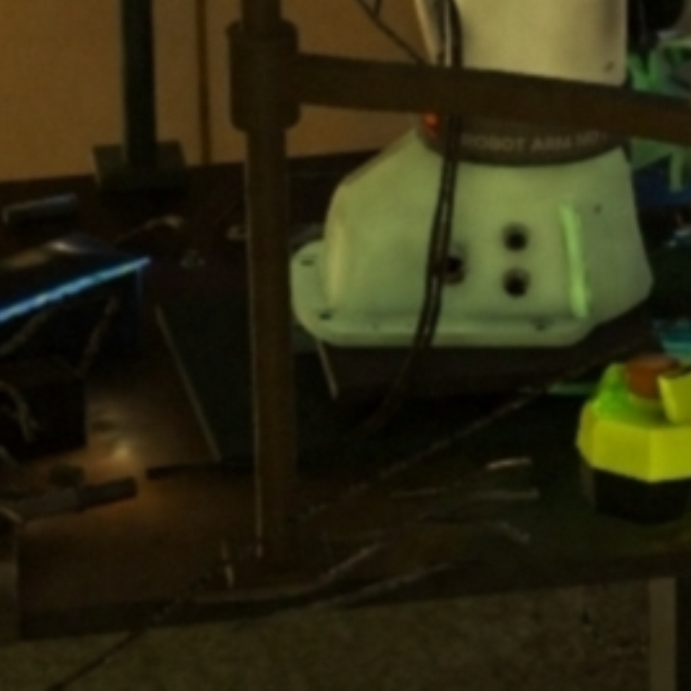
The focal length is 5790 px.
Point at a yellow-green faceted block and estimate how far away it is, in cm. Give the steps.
Pixel: (640, 426)
Edge pixels: (628, 520), (677, 358)
Apparent span = sqrt((677 - 628)**2 + (520 - 358)**2) = 169 px
Real span ~ 9.9 cm
Depth = focal length * real span / apparent span = 5790 * 9.9 / 169 = 339.2 cm
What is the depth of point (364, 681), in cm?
484.0
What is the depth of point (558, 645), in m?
4.901
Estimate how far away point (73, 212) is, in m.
3.787
